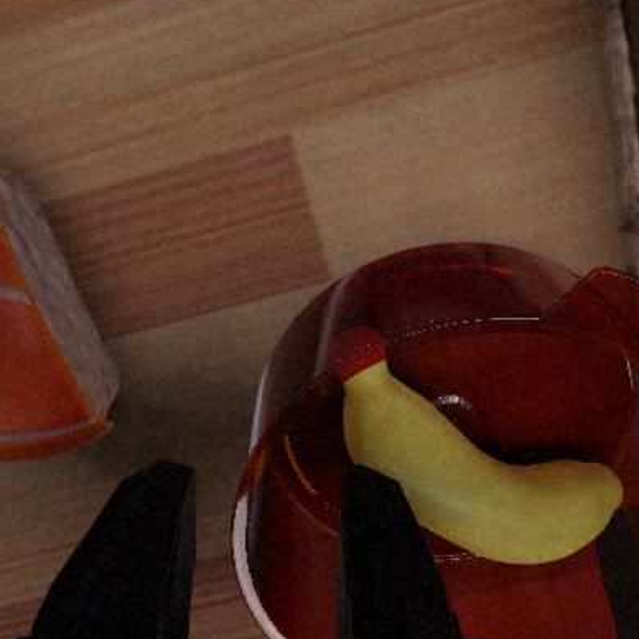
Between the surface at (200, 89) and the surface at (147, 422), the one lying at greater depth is the surface at (147, 422).
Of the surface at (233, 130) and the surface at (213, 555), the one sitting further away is the surface at (213, 555).
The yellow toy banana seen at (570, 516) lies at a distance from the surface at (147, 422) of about 87 mm.
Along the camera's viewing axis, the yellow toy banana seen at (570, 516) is 183 mm out.
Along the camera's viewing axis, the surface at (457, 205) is 172 mm out.
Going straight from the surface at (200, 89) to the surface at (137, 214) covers 26 mm.
